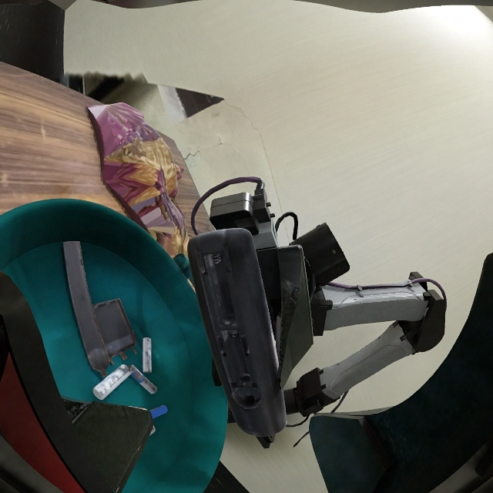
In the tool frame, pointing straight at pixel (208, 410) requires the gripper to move down.
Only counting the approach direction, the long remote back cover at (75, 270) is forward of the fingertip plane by 5 in.
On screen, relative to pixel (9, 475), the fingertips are higher.
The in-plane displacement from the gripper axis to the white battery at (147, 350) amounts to 4 in to the left and 2 in down.
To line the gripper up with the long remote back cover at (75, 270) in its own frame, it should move 7 in to the left and 2 in up.
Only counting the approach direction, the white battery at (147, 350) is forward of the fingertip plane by 6 in.
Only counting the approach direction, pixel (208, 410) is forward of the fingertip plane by 7 in.
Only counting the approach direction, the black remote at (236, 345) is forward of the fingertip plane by 3 in.
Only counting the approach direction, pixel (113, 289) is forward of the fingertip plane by 7 in.
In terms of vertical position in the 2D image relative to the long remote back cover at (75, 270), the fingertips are further down.
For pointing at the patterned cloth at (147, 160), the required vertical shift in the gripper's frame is up.
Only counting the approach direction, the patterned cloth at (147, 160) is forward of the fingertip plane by 13 in.
